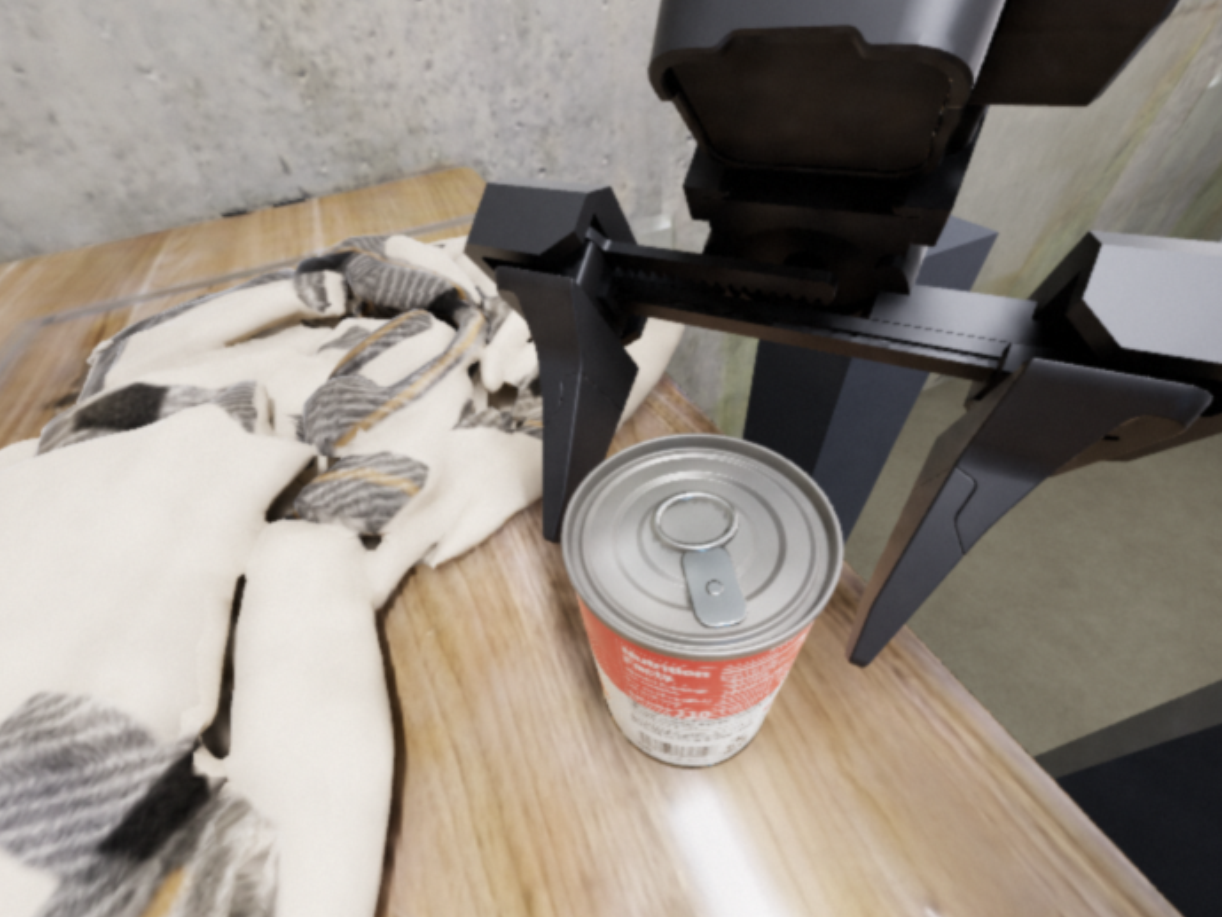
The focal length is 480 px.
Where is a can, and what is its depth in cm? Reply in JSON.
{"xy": [690, 667], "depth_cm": 10.1}
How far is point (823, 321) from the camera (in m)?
0.126
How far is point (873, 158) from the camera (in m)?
0.094
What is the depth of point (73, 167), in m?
0.551
